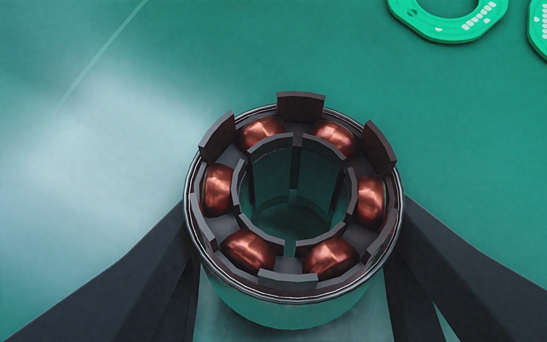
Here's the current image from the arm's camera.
Please give distance of the ring board at (479,22) from the copper wound silver stator at (351,160).
Options: 22 millimetres | 98 millimetres | 206 millimetres | 47 millimetres
98 millimetres
How far is it from the spot at pixel (297,297) over to the spot at pixel (345,102)?
Options: 48 millimetres | 83 millimetres
83 millimetres
How far does the camera sit from the copper wound silver stator at (351,160)?
Options: 104 millimetres | 54 millimetres | 392 millimetres | 202 millimetres
104 millimetres
